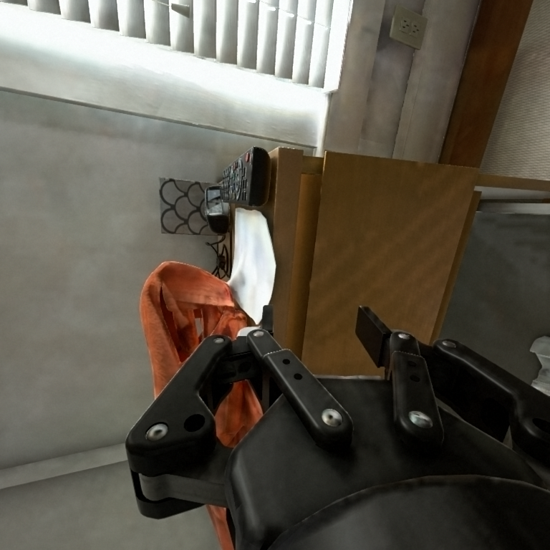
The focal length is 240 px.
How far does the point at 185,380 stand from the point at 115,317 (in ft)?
2.354

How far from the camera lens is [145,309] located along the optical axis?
0.290 meters

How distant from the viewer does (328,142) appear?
66.9cm

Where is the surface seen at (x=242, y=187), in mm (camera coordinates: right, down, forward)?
(-31, -82, 221)

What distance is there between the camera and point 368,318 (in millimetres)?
145

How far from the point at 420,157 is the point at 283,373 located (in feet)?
3.230

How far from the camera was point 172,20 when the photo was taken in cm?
46.0

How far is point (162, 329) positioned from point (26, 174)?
53.9 cm

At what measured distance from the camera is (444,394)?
0.367ft

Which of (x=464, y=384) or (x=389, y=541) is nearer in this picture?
(x=389, y=541)

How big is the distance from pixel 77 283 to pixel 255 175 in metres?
0.647

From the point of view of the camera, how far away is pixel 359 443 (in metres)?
0.067

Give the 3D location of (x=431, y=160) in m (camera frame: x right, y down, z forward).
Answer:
(0.551, -0.405, 0.831)

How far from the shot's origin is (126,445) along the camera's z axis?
2.49 inches

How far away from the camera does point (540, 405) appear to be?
78 mm

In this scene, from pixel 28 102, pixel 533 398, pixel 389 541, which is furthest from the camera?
pixel 28 102

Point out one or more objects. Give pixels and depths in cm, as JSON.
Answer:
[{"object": "black power cord", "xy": [220, 263], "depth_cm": 50.9}, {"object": "white sheet", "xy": [256, 256], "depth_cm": 26.5}, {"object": "black remote", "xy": [245, 187], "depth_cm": 21.2}]

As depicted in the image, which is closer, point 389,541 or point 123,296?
point 389,541
